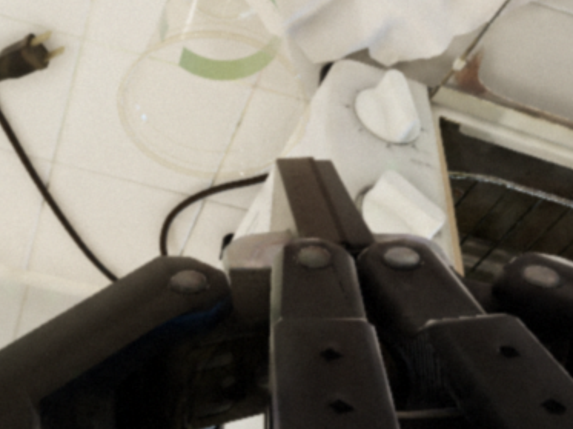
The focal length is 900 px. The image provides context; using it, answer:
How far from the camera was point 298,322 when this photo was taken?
0.340 ft

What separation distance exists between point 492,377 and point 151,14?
1.500 feet

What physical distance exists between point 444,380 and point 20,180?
0.565 m

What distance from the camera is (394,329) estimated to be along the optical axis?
4.57 inches

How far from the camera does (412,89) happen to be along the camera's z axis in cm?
52.4

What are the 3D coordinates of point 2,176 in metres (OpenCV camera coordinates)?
(-0.202, -0.027, 0.623)

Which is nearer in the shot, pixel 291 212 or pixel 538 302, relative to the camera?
pixel 538 302

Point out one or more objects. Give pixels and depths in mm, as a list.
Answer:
- black power plug [14,62]: 528 mm
- clear cup [218,69]: 504 mm

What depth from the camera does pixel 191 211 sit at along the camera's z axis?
2.130 ft

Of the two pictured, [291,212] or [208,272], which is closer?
[208,272]

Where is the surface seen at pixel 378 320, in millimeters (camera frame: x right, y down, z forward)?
(12, 14, 121)

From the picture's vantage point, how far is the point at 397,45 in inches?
20.05

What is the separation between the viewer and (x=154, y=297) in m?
0.115

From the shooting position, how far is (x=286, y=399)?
3.59 inches

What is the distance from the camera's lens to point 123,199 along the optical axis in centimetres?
64.0

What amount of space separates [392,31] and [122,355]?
1.378 ft
